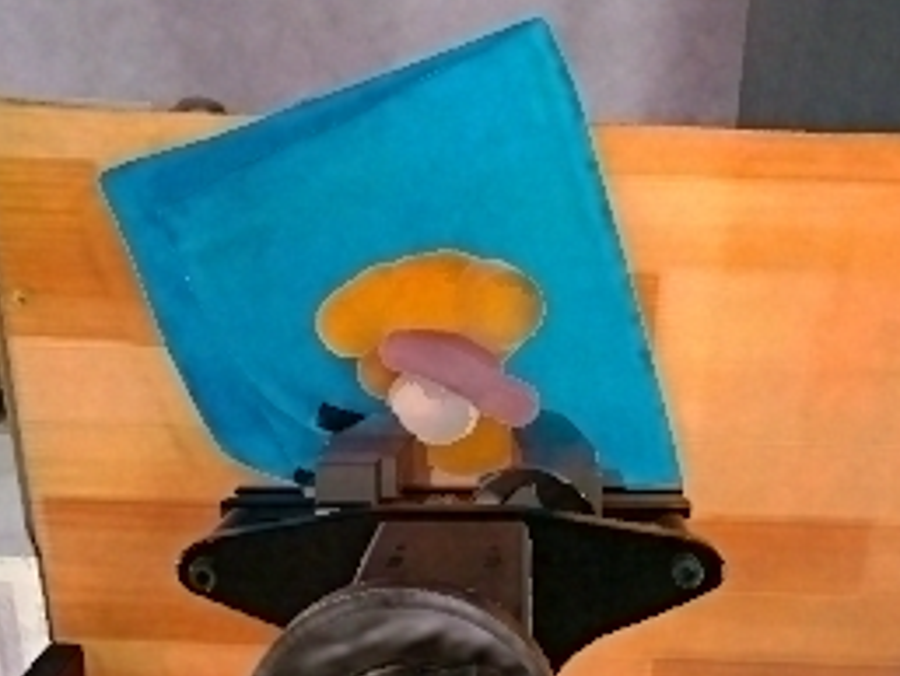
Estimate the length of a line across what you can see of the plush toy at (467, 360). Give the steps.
True size ≈ 5.0 cm
Opposite edges: (391, 262), (518, 426)
Size in the image = √((518 − 391)² + (426 − 262)²) = 207 px
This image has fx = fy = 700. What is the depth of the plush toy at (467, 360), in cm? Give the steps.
Depth = focal length × true size ÷ size in the image = 700 × 5.0 ÷ 207 = 16.9 cm
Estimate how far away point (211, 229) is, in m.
0.216
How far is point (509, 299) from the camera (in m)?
0.149
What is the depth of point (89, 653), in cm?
26.5
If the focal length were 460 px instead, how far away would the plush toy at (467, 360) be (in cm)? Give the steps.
Depth = focal length × true size ÷ size in the image = 460 × 5.0 ÷ 207 = 11.1 cm
